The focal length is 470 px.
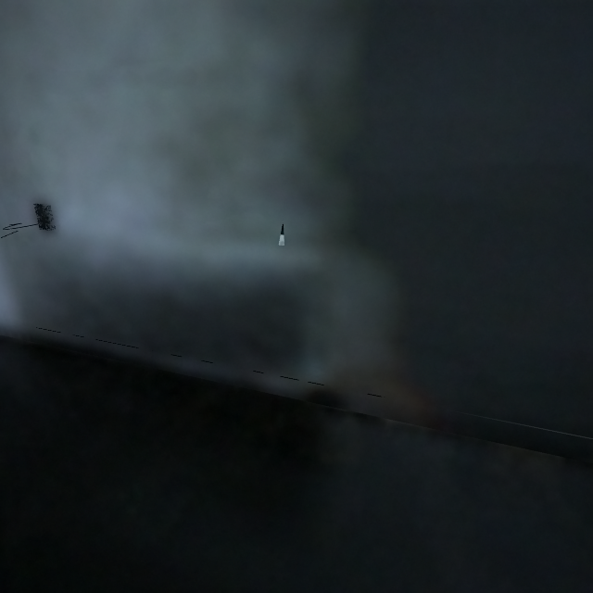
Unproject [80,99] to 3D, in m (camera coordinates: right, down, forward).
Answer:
(-0.785, -0.714, 1.687)

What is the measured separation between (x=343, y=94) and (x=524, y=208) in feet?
1.934

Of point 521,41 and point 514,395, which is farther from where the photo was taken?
point 514,395

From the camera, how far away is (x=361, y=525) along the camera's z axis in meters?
1.227

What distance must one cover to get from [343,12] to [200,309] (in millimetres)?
1105

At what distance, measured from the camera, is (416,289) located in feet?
4.724

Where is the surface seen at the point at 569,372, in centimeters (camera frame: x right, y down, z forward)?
(78.9, 21.8, 134.6)

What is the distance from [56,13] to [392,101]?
3.997 feet

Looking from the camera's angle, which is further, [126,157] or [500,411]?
[126,157]

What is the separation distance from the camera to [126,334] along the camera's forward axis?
202.8 centimetres

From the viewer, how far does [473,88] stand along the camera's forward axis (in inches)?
46.94

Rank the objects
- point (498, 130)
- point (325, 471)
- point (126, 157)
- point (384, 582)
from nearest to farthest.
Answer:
1. point (384, 582)
2. point (498, 130)
3. point (325, 471)
4. point (126, 157)

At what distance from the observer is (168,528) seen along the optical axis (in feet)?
4.063

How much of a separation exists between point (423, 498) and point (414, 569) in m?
0.231

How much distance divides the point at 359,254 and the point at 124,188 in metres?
0.929

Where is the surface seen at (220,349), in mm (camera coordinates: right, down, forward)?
(-303, 211, 1845)

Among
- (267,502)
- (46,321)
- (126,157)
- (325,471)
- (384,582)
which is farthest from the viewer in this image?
(46,321)

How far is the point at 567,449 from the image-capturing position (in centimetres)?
142.9

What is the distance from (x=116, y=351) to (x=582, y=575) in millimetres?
1833

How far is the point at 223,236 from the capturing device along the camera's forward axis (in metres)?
1.651

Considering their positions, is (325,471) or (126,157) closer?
(325,471)

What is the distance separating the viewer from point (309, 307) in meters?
1.613

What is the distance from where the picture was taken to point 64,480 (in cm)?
141.6
